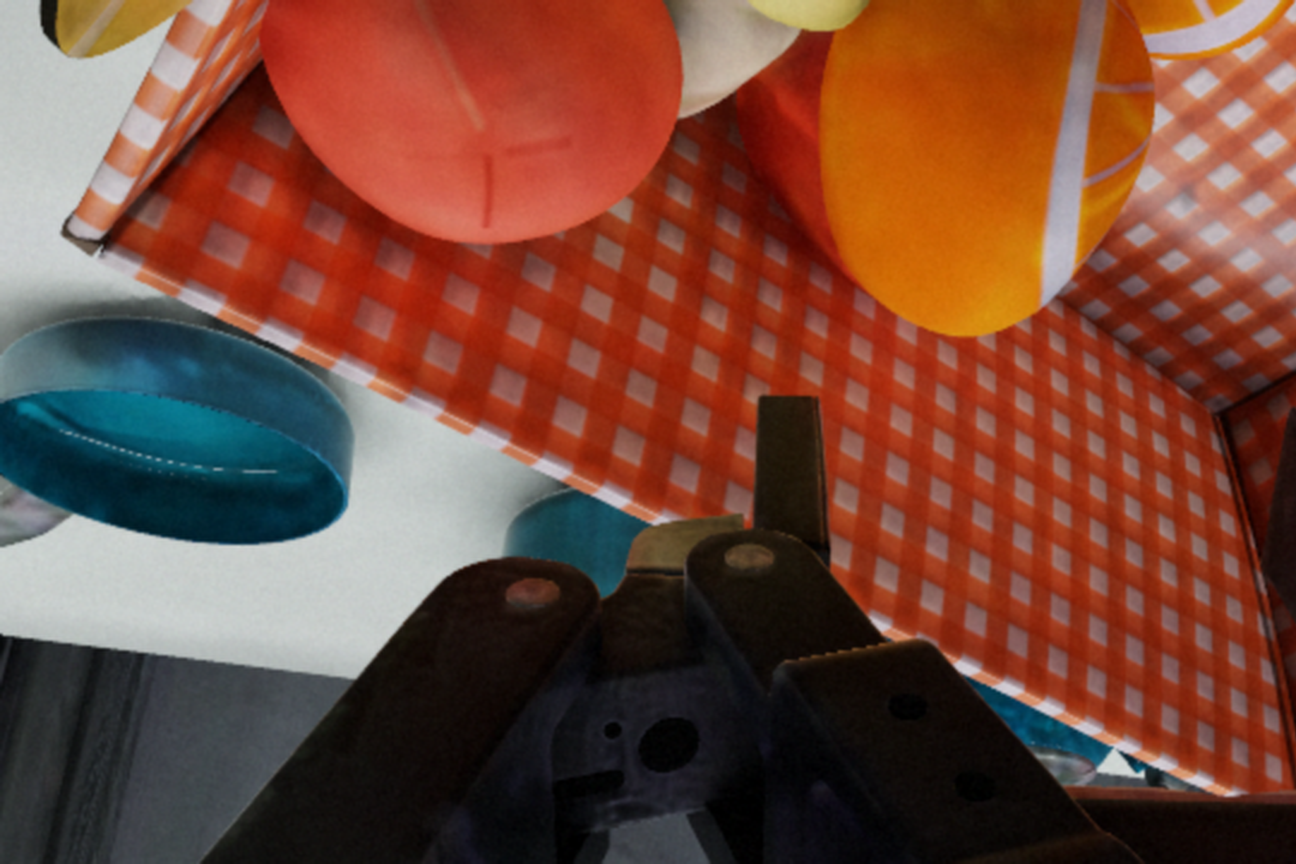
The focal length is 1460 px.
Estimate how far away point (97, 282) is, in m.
0.424
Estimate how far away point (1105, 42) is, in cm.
18.7
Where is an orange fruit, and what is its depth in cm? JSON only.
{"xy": [927, 133], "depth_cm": 18.2}
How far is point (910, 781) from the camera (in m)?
0.090
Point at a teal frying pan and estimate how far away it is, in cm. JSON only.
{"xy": [181, 414], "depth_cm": 48.9}
